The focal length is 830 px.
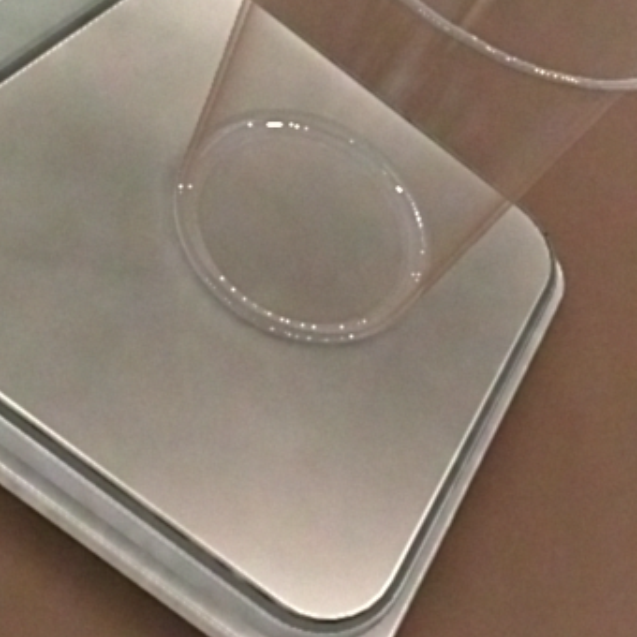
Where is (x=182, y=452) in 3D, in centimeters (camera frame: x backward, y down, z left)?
(-17.2, 2.7, 2.7)

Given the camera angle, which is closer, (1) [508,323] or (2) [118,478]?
(2) [118,478]

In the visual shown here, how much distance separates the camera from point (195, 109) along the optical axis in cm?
21.1

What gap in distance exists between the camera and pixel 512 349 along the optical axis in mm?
214

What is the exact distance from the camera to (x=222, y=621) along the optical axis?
6.77 inches

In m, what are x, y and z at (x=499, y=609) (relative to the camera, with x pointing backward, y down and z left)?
(-0.223, 0.078, -0.049)

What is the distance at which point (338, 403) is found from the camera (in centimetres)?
18.9

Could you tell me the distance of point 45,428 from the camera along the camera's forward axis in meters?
0.165

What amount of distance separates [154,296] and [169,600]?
64 millimetres

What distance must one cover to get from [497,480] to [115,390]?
0.120 m

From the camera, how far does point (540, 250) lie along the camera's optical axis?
0.233m

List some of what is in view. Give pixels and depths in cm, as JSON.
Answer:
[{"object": "silver electronic scale", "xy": [45, 293], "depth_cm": 17.7}]

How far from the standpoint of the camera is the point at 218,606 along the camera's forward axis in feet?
0.567

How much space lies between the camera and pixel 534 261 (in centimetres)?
23.0

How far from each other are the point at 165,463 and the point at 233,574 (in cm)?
2.5

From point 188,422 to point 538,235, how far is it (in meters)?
0.118
